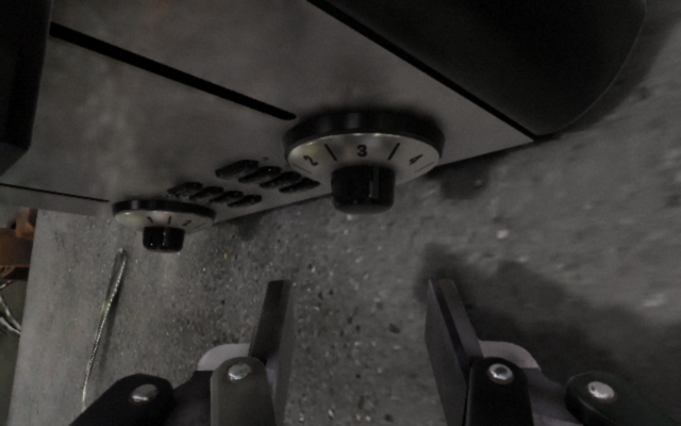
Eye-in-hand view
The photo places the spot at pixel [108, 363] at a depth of 39.3 centimeters.
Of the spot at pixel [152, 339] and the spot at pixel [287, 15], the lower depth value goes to the spot at pixel [287, 15].
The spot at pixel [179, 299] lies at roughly 32.3 centimeters from the camera.
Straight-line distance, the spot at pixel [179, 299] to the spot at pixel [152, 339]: 4.6 centimeters.
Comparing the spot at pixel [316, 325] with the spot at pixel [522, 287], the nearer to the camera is the spot at pixel [522, 287].
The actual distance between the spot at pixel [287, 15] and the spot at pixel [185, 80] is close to 4.1 centimeters.
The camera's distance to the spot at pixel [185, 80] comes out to 11.5 centimeters.
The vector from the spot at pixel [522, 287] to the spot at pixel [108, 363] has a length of 36.2 centimeters.
